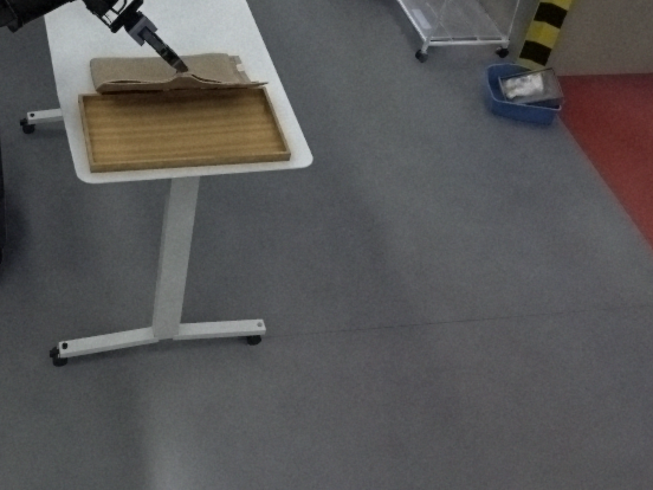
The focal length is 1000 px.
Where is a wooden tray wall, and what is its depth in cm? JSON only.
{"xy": [84, 96], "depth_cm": 247.8}
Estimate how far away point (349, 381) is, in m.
2.941
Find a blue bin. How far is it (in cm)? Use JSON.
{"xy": [495, 101], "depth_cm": 395.8}
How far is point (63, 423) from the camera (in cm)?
271.4
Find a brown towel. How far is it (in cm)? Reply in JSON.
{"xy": [205, 65], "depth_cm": 265.0}
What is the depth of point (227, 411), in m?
2.810
